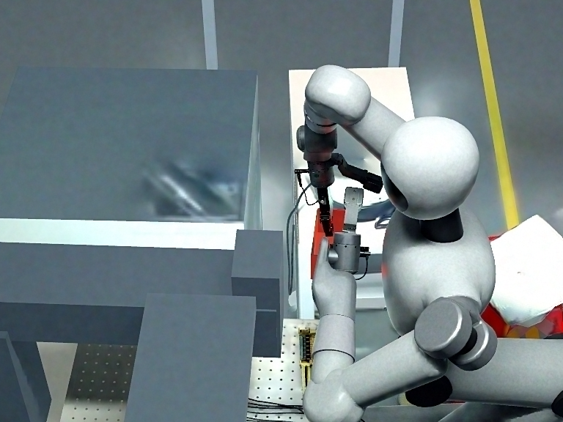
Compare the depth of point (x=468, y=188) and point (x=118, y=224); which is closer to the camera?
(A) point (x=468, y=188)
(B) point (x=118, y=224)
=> (A) point (x=468, y=188)
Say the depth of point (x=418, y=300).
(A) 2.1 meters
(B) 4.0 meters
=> (A) 2.1 meters
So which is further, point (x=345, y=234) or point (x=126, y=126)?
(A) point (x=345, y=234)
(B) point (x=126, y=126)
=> (B) point (x=126, y=126)
